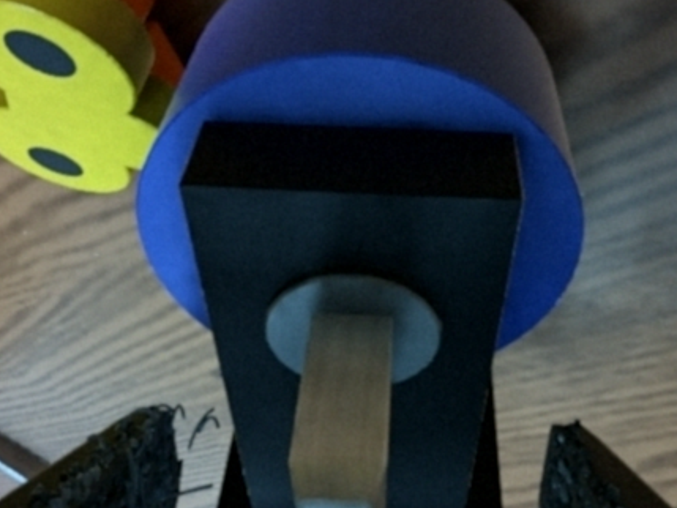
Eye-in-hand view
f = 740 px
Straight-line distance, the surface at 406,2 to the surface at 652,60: 1.5 in.
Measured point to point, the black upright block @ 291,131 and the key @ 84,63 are 1.6 in apart.
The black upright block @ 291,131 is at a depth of 2.8 in.
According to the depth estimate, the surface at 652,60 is 3.7 in from the camera.
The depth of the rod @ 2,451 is 10.7 in.
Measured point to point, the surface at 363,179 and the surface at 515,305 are 1.3 in apart.
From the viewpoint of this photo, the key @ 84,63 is 3.8 in away.
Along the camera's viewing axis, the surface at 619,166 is 4.2 in out.
